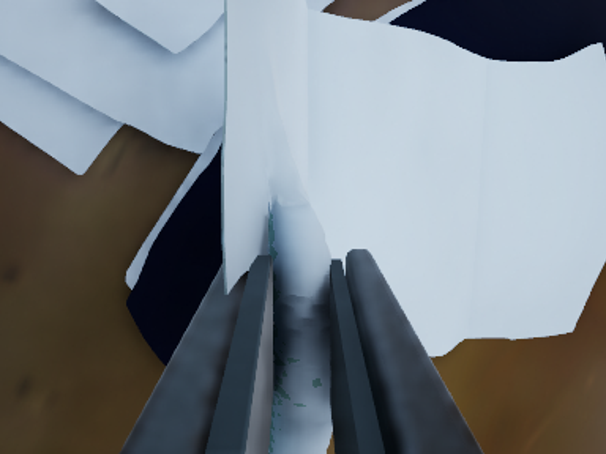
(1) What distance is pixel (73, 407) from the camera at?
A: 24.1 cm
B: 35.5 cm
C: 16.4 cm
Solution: A: 24.1 cm
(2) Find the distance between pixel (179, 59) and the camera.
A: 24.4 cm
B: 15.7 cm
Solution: A: 24.4 cm
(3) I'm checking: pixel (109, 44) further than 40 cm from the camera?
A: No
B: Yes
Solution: A: No
